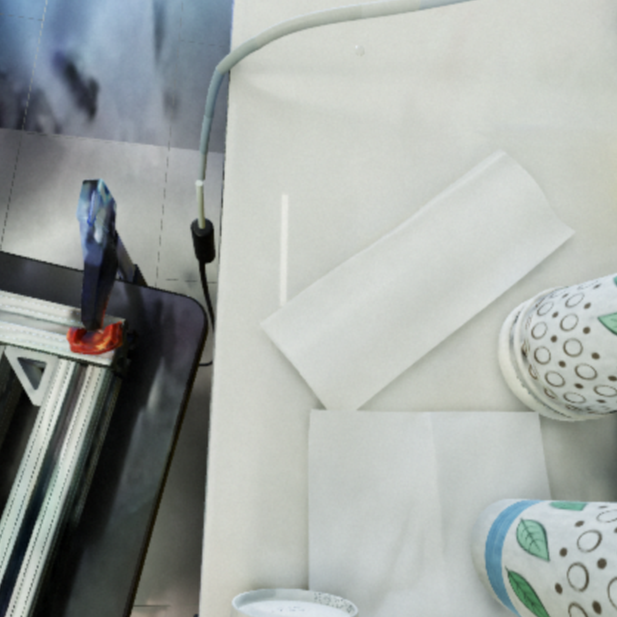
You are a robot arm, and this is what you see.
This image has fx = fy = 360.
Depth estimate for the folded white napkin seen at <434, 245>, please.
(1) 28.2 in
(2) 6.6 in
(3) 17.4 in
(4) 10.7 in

(4) 10.7 in

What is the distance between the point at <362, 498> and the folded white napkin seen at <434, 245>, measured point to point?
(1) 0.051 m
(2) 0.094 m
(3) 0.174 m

(3) 0.174 m

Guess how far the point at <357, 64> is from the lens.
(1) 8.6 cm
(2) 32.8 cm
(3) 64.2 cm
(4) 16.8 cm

(2) 32.8 cm

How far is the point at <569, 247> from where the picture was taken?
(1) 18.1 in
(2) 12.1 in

(2) 12.1 in

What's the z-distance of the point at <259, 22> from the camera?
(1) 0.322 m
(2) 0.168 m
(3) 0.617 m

(1) 0.322 m

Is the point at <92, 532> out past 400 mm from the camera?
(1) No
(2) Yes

(1) No

